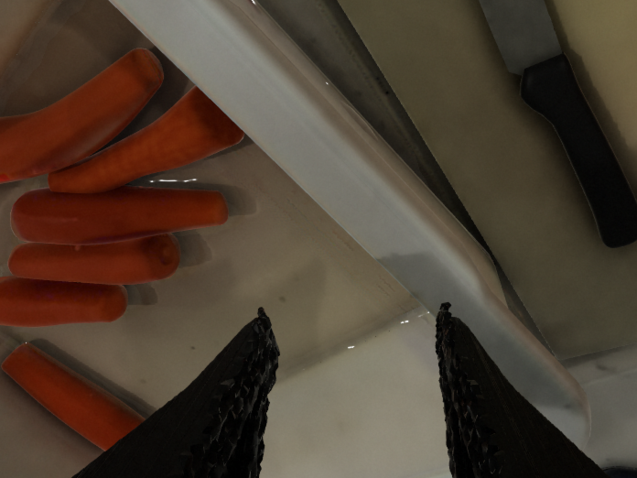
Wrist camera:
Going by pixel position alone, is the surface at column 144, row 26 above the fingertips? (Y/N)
Y
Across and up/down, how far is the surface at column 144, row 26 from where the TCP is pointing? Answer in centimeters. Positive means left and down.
[5.1, -7.1]
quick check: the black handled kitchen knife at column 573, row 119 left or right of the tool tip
right
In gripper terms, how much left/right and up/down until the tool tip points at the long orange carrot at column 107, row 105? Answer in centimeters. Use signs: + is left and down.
[11.2, -1.7]
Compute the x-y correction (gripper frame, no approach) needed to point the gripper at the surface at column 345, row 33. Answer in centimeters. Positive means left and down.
[0.8, -4.7]
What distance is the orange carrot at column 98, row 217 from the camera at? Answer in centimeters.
24.9
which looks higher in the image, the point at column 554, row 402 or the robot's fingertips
the robot's fingertips
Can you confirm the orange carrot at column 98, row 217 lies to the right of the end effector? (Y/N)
N
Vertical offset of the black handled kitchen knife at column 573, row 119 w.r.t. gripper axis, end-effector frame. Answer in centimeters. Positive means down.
-2.6
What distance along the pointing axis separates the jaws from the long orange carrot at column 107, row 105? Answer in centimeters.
11.1
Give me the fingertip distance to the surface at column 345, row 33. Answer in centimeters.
12.7
